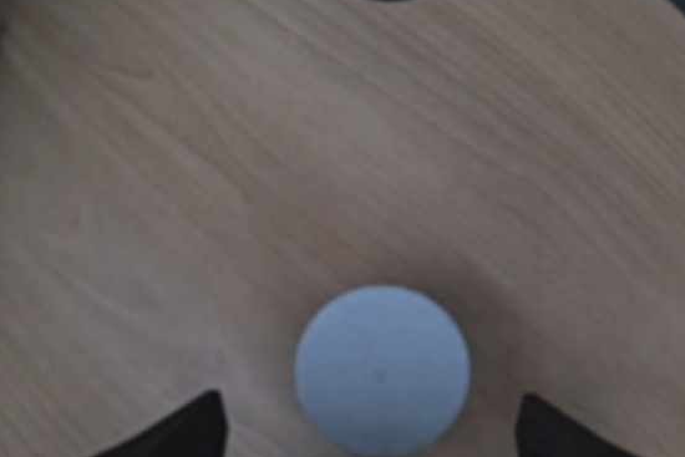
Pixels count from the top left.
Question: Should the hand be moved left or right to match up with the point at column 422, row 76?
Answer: right

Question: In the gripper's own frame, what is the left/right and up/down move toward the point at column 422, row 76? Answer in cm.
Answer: right 1.9 cm / up 7.5 cm

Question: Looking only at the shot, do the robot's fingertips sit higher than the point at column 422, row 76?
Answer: no

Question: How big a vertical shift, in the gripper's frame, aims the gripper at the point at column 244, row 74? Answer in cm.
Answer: up 7.9 cm

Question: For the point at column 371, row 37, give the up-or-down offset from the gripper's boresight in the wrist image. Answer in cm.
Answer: up 9.0 cm

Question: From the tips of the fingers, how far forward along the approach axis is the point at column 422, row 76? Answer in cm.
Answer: 9.2 cm

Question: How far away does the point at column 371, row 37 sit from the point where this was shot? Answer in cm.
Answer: 16.5 cm

